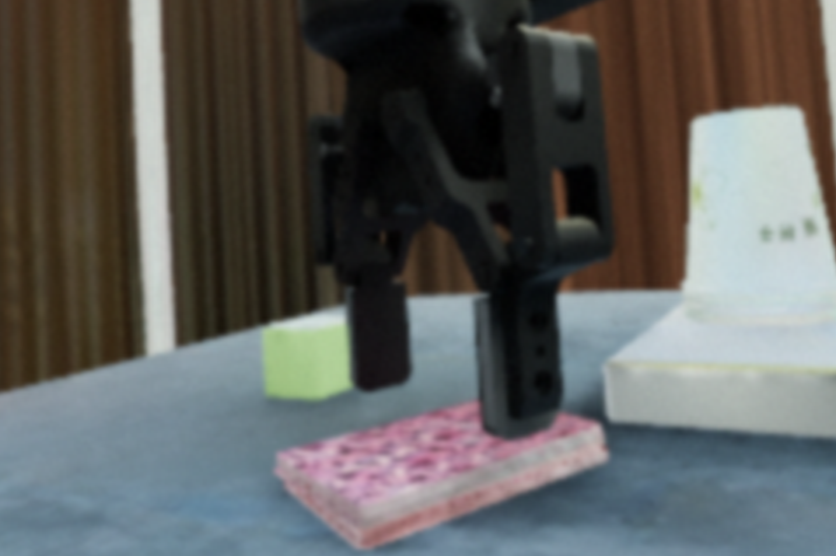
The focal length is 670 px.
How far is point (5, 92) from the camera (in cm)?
69.4
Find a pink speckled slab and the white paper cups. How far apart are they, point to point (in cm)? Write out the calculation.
Pink speckled slab: at (379, 529), depth ~ 16.9 cm
White paper cups: at (732, 169), depth ~ 32.6 cm
Difference in the image plane ~ 17.4 cm
Depth difference = 32.6 - 16.9 = 15.7 cm
Total distance = sqrt(difference in the image plane**2 + depth difference**2) = sqrt(17.4**2 + 15.7**2) = 23.4 cm
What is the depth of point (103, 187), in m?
0.81
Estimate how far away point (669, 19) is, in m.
1.08
